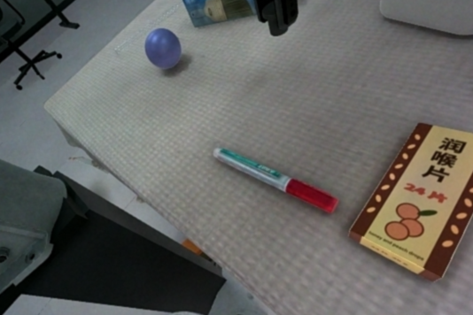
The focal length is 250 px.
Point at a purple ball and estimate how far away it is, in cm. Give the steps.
Pixel: (160, 52)
Opposite edges: (150, 61), (176, 35)
Apparent span = √((176 - 150)² + (61 - 35)²) = 37 px
Physical span ≈ 6.2 cm
Depth = focal length · physical span / apparent span = 250 · 6.2 / 37 = 41.9 cm
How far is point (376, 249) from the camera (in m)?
0.19
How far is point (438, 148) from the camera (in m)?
0.20
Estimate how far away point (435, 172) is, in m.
0.20
